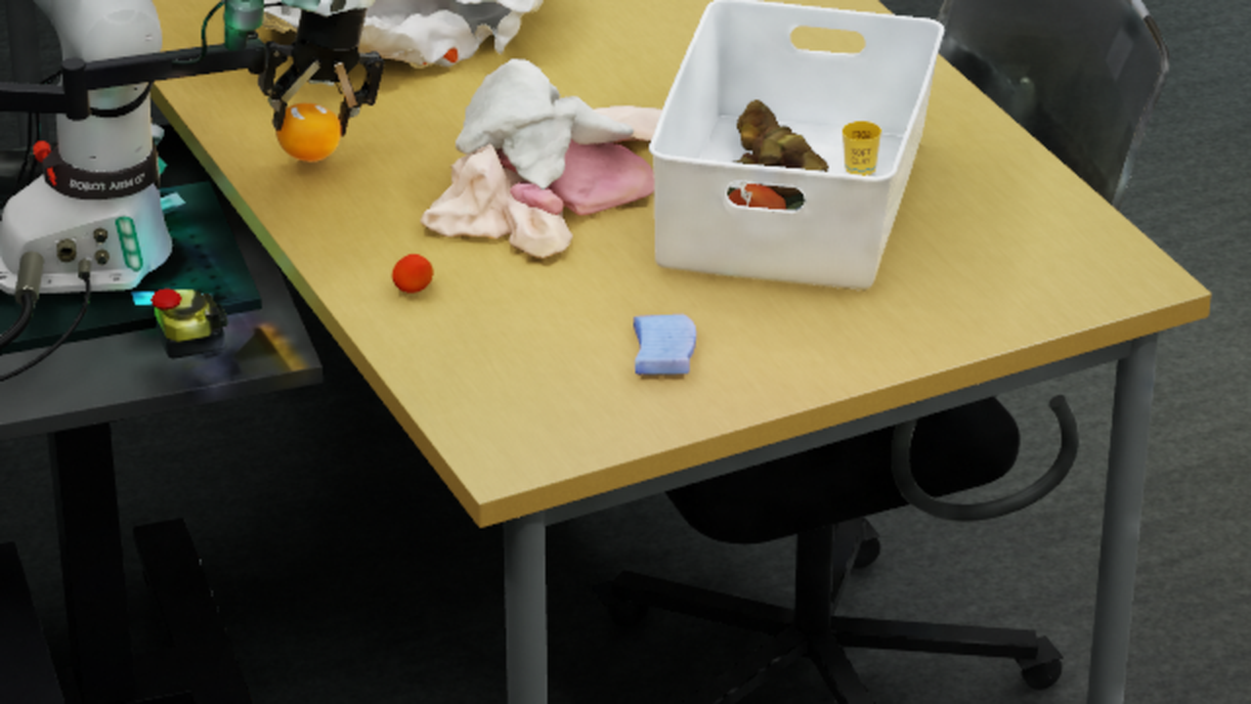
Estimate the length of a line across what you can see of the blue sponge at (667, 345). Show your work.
True size: about 6.1 cm
Edge pixels: (639, 345), (695, 345)
Size in pixels = 695 - 639 = 56 px
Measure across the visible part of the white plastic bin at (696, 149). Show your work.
True size: about 30.0 cm
Edge pixels: (655, 129), (914, 156)
Size in pixels = sqrt((914 - 655)^2 + (156 - 129)^2) = 260 px
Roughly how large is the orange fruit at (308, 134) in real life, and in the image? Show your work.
True size: about 7.2 cm
Edge pixels: (297, 160), (321, 105)
Size in pixels = sqrt((321 - 297)^2 + (160 - 105)^2) = 60 px
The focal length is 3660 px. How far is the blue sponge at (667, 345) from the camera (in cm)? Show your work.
Depth = focal length * true size / size in pixels = 3660 * 6.1 / 56 = 398.7 cm
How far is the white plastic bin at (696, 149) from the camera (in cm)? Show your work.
Depth = focal length * true size / size in pixels = 3660 * 30.0 / 260 = 422.3 cm
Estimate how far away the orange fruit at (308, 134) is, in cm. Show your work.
Depth = focal length * true size / size in pixels = 3660 * 7.2 / 60 = 439.2 cm
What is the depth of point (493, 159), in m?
4.241
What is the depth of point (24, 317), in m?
4.217
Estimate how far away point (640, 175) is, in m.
4.333
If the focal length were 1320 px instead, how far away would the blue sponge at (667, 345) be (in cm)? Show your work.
Depth = focal length * true size / size in pixels = 1320 * 6.1 / 56 = 143.8 cm
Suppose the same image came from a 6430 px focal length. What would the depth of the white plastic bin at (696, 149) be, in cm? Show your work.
Depth = focal length * true size / size in pixels = 6430 * 30.0 / 260 = 741.9 cm
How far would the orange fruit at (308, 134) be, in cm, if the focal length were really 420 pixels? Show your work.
Depth = focal length * true size / size in pixels = 420 * 7.2 / 60 = 50.4 cm
